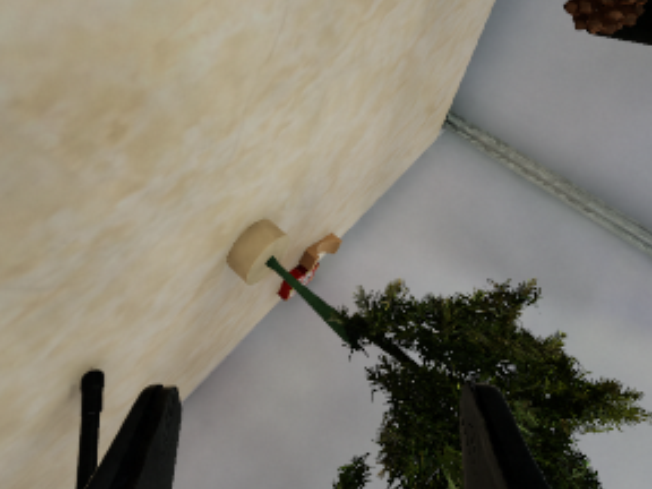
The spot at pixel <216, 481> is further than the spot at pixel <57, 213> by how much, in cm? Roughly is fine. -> ~39 centimeters
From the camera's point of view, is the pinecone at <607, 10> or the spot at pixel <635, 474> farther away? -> The spot at pixel <635, 474>
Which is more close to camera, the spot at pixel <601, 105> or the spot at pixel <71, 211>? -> The spot at pixel <71, 211>
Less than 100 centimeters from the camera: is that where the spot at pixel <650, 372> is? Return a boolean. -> True
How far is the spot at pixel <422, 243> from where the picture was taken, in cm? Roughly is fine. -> ~79 centimeters
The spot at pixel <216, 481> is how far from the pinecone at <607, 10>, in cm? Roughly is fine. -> ~64 centimeters
